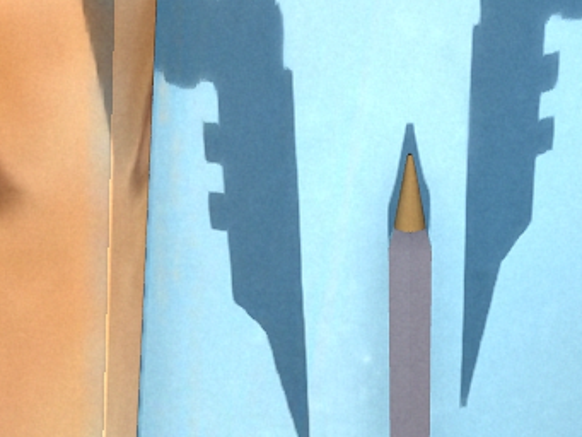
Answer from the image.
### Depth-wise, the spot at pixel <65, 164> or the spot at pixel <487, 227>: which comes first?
The spot at pixel <65, 164>

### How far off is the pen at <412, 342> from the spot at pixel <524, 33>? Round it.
Approx. 6 centimeters

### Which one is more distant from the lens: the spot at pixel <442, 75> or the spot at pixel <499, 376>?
The spot at pixel <499, 376>

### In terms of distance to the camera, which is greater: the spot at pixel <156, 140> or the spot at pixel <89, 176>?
The spot at pixel <156, 140>

